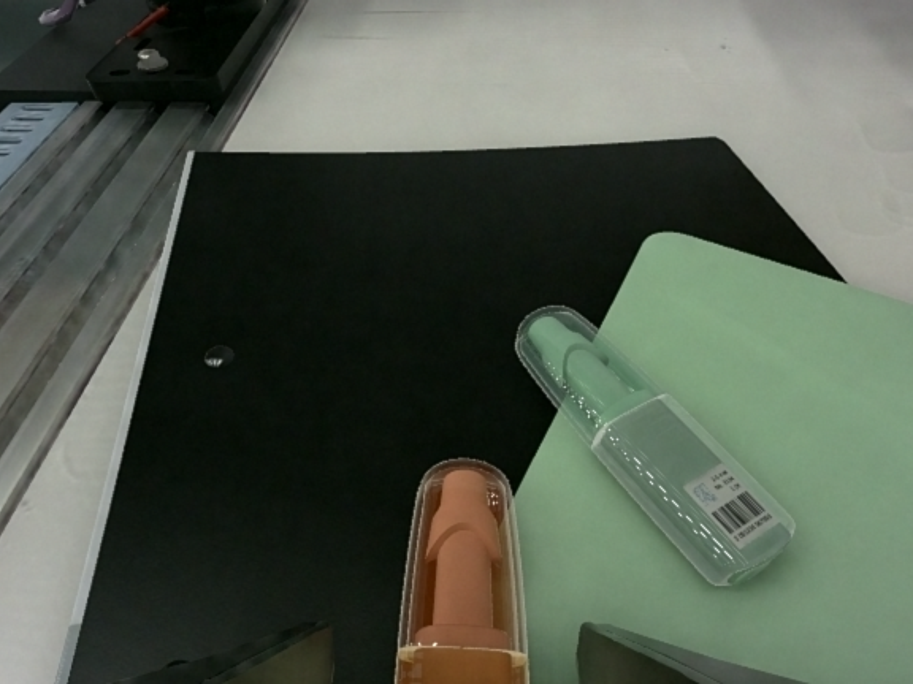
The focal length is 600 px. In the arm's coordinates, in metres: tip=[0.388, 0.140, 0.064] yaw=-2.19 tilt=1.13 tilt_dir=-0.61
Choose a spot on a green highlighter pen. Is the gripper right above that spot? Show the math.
Green highlighter pen: at (691, 490)
Going straight down, the gripper lands at: (456, 631)
Offset right in the image ≈ 0.054 m
Offset up in the image ≈ 0.031 m
Image right, in the arm's axes = (cos(yaw), sin(yaw)) = (cos(-2.19), sin(-2.19)) = (-0.580, -0.814)
Image up, in the arm's axes = (-sin(yaw), cos(yaw)) = (0.814, -0.580)
Move = offset right × image right + offset up × image up = 0.054 × (-0.580, -0.814) + 0.031 × (0.814, -0.580) = (-0.006, -0.062) m
Goal = tip + move = (0.388, 0.140) + (-0.006, -0.062) = (0.382, 0.078) m
Distance to move = √((-0.006)² + (-0.062)²) = 0.062 m
Lined up (within 0.02 m)? 0.062 ≥ 0.02, so no
